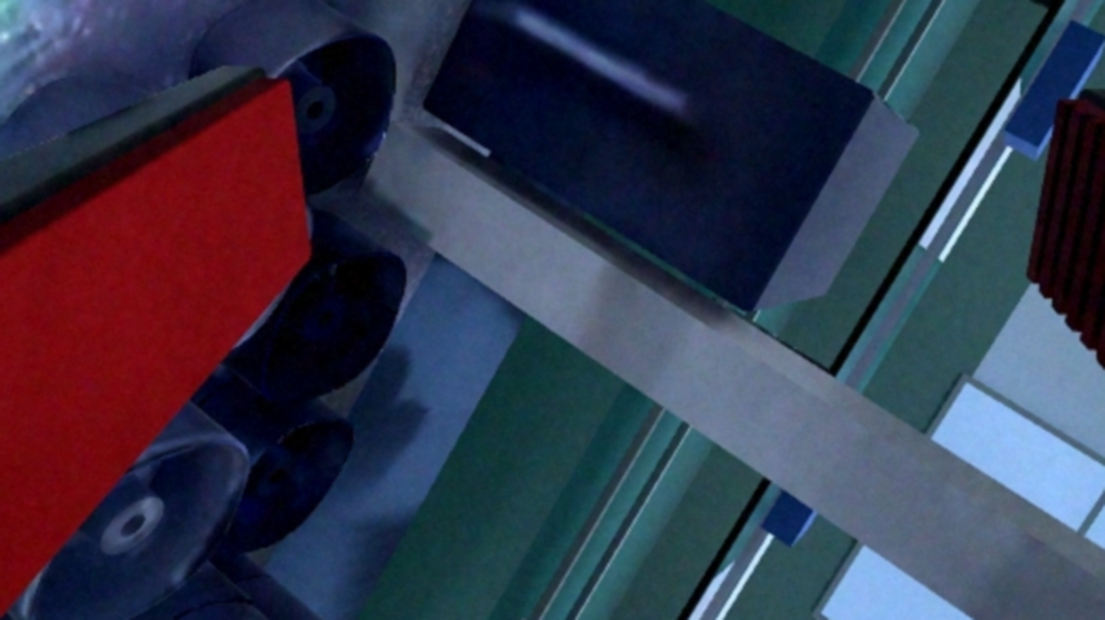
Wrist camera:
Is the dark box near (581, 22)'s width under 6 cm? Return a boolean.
False
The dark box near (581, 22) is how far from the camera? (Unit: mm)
Roughly 536 mm.
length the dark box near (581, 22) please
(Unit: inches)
Roughly 10.5 in.
